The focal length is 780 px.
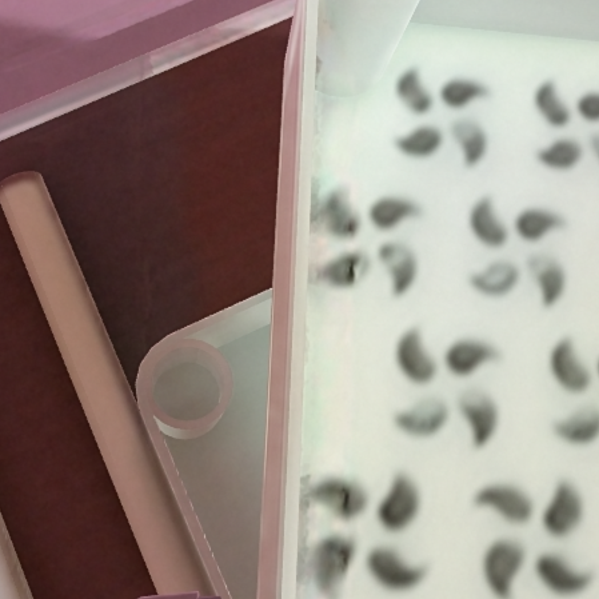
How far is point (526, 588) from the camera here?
0.12 metres

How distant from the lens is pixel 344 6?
0.374ft

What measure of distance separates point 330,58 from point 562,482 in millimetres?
78

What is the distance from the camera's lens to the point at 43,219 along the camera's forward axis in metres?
0.24

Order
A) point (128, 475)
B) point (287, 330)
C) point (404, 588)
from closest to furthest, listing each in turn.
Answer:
point (287, 330)
point (404, 588)
point (128, 475)

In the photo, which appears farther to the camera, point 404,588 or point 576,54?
point 576,54

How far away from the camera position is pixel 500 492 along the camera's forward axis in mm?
126

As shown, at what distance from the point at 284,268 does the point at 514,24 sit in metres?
0.07

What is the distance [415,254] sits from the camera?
0.437ft

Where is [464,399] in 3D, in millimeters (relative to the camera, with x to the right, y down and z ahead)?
(27, 16, 128)

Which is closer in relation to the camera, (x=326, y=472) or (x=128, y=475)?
(x=326, y=472)

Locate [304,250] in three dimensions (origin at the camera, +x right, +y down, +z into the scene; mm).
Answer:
(1, -6, 100)

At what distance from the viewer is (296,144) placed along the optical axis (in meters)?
0.10

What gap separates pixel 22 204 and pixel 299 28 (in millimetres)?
156

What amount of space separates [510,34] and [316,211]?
0.176ft

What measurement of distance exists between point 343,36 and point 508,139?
0.04m

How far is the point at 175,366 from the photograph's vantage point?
173 mm

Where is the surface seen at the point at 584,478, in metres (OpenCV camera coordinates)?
(0.046, 0.029, 0.128)

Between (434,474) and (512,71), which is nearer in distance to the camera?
(434,474)

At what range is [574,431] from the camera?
0.426 ft

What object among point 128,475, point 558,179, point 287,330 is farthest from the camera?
point 128,475

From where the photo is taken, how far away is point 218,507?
0.18 metres

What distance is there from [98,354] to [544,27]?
0.510 ft
